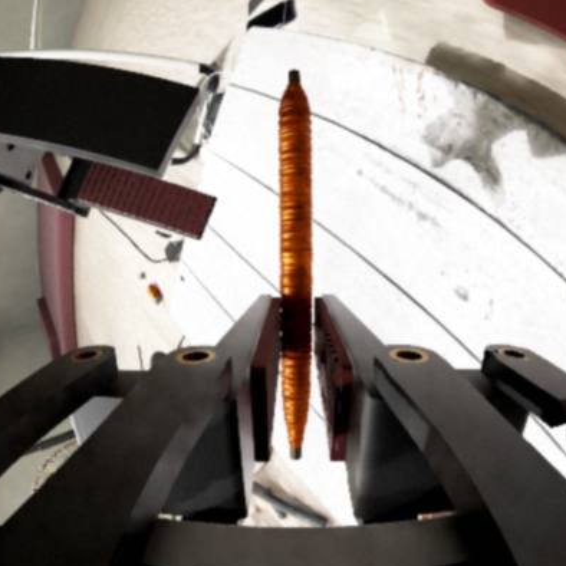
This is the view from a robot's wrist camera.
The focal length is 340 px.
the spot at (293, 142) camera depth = 4.7 in
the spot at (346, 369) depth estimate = 2.3 in
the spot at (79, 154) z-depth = 2.6 in
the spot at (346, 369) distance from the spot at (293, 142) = 3.6 in
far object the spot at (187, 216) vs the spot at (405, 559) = the spot at (187, 216)
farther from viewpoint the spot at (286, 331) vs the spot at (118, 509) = the spot at (286, 331)
